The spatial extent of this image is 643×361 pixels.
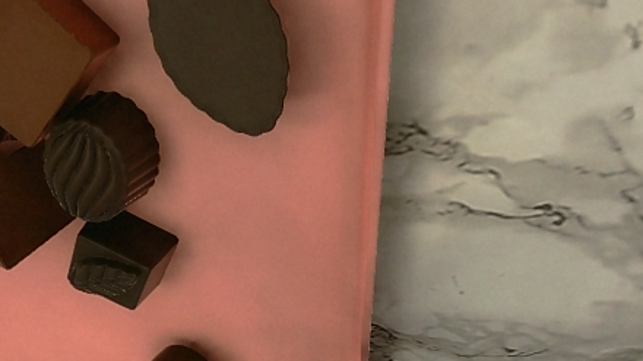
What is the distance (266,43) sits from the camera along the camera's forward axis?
0.09m

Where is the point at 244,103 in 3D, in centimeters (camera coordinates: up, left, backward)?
(1.6, 1.7, -9.7)

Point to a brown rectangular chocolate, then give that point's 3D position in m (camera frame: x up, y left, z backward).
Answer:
(34,59), at (0.027, 0.065, -0.103)

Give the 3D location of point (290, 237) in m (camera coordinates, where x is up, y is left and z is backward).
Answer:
(-0.018, 0.010, -0.134)

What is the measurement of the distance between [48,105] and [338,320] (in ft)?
0.35

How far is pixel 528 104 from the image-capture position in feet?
0.35

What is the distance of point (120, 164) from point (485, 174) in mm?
95

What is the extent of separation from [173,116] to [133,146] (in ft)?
0.04

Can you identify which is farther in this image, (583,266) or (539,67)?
(583,266)

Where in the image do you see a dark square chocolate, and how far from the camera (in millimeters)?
(113,263), 129 millimeters

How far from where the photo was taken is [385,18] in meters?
0.09

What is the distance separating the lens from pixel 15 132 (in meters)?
0.11

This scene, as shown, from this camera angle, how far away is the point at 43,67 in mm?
104

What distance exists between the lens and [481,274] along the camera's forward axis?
0.13 metres

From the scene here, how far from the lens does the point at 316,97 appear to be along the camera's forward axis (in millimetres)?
111

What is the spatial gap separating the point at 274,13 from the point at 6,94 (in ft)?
0.23

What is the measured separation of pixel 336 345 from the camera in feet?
0.51

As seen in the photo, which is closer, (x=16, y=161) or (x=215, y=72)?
(x=215, y=72)
